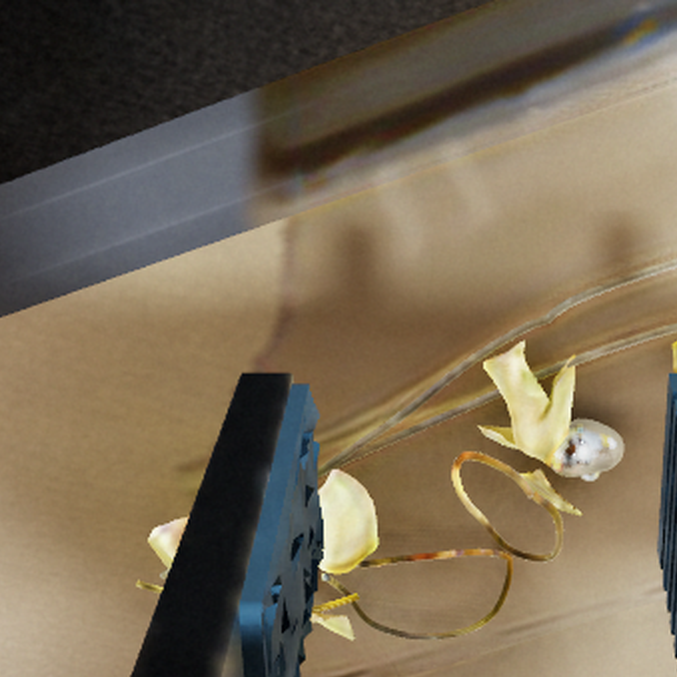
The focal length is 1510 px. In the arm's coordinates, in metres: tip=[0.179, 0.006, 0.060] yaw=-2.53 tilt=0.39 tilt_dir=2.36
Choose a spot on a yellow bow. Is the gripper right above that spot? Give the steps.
Yellow bow: at (540, 432)
Spot straight below the gripper: above the picture
Error right in the picture ≈ 0.019 m
Error up in the picture ≈ -0.130 m
Picture right, in the arm's axes = (cos(yaw), sin(yaw)) = (cos(-2.53), sin(-2.53)) = (-0.819, -0.574)
Picture up, in the arm's axes = (-sin(yaw), cos(yaw)) = (0.574, -0.819)
Move = error right × picture right + error up × picture up = 0.019 × (-0.819, -0.574) + (-0.130) × (0.574, -0.819) = (-0.090, 0.096) m
Goal = tip + move = (0.179, 0.006) + (-0.090, 0.096) = (0.089, 0.102) m
Distance to move = √((-0.090)² + 0.096²) = 0.132 m
Lined up (within 0.02 m)? 0.132 ≥ 0.02, so no
